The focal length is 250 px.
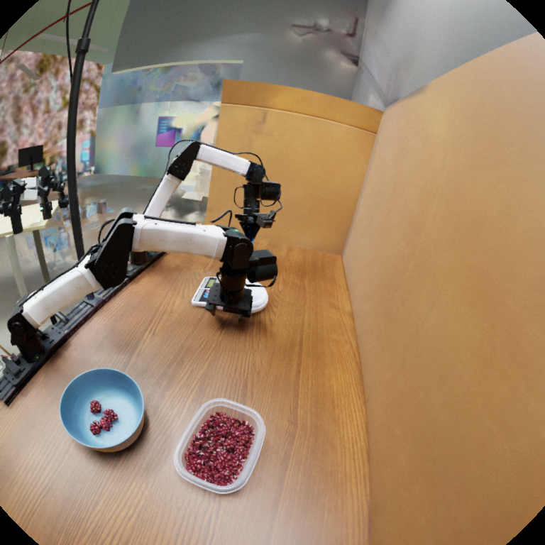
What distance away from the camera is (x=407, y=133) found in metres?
0.556

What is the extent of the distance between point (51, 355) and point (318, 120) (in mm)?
1221

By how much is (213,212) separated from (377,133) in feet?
2.822

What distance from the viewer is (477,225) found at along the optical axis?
0.259 meters

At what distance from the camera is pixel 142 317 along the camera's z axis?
61.0 cm

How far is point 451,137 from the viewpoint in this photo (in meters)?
0.331

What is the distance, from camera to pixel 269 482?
31.5 cm

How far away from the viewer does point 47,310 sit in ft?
1.091

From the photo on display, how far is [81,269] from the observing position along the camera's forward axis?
0.342 m

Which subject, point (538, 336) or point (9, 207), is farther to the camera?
point (9, 207)

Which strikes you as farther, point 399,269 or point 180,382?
point 399,269

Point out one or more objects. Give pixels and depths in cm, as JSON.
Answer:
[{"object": "clear plastic container", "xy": [224, 406], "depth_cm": 38.1}, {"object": "red beans", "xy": [208, 453], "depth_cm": 32.5}, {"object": "blue bowl", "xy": [86, 385], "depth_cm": 35.0}]

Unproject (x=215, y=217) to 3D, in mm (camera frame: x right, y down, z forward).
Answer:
(-285, -274, 1190)

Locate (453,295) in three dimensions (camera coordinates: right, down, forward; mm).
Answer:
(268, 34, 296)

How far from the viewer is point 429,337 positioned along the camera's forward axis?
13.16 inches

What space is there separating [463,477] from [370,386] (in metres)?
0.360

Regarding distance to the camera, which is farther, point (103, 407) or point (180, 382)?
point (180, 382)

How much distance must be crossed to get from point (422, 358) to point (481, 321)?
0.139 m
